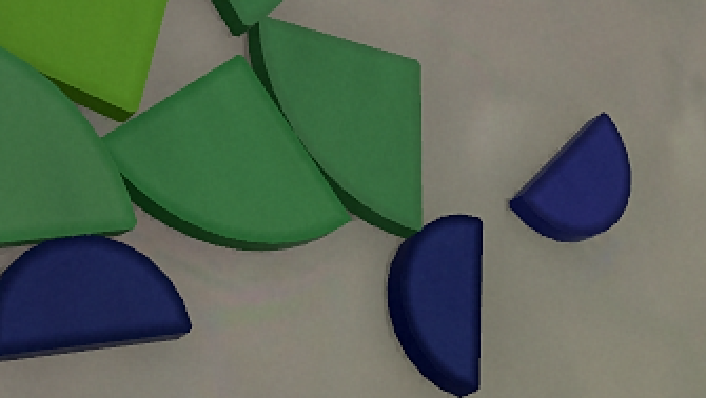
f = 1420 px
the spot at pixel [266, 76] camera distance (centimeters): 18.4
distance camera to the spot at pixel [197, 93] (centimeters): 17.6
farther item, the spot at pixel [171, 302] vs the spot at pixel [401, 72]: spot at pixel [401, 72]
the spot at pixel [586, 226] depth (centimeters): 20.6
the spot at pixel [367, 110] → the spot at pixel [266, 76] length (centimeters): 1.5
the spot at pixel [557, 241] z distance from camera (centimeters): 20.6
